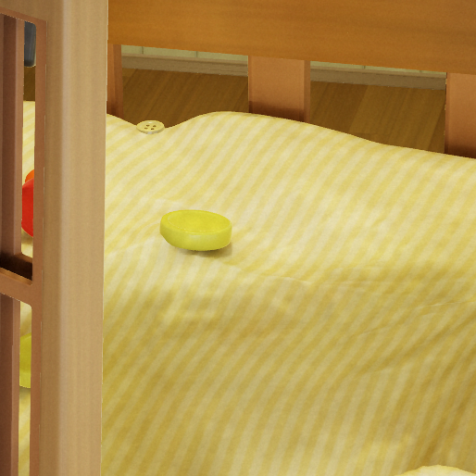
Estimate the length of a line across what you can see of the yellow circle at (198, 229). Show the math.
True size ≈ 3.2 cm
Edges: (160, 226), (231, 233)
Size in the image = √((231 − 160)² + (233 − 226)²) = 71 px
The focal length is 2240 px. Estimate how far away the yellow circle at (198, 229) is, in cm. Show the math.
Depth = focal length × true size / size in the image = 2240 × 3.2 / 71 = 101.0 cm
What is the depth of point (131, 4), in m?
1.129
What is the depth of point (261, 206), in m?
1.037
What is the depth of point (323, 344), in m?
0.920
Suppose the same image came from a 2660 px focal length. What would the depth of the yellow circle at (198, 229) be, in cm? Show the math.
Depth = focal length × true size / size in the image = 2660 × 3.2 / 71 = 119.9 cm
